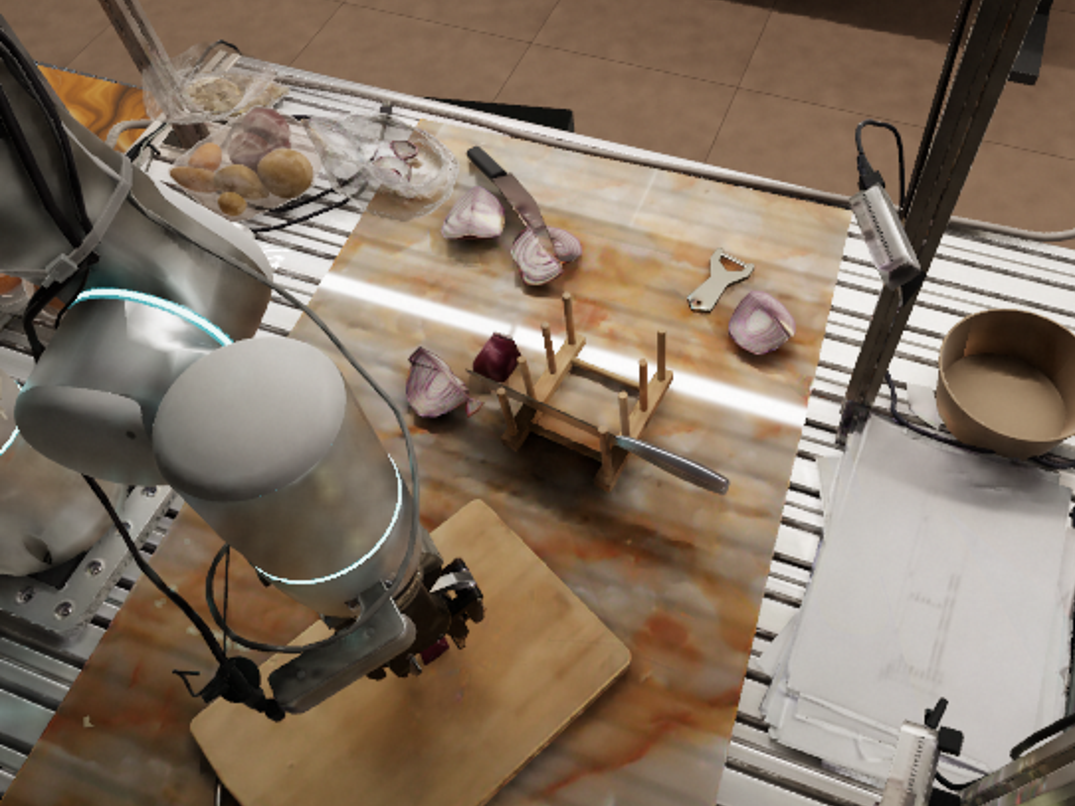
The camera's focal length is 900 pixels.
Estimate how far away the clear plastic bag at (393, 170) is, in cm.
112.8
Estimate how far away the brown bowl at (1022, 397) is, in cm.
98.9
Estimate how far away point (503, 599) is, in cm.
86.8
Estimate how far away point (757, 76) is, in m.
2.43
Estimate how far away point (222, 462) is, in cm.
43.4
